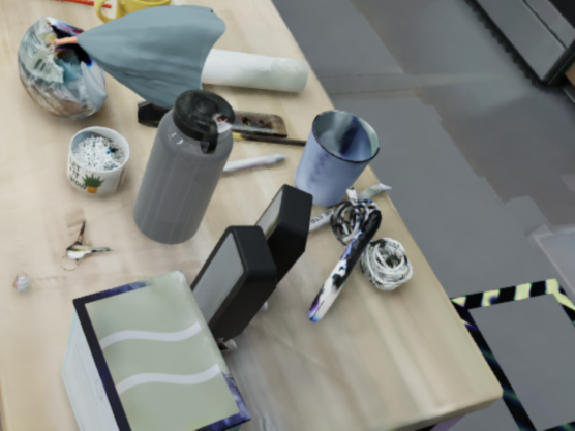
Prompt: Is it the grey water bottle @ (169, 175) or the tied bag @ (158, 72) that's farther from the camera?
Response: The tied bag.

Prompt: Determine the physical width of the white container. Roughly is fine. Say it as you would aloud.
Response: Eight centimetres.

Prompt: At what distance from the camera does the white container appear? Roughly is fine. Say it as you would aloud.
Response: Ninety-one centimetres.

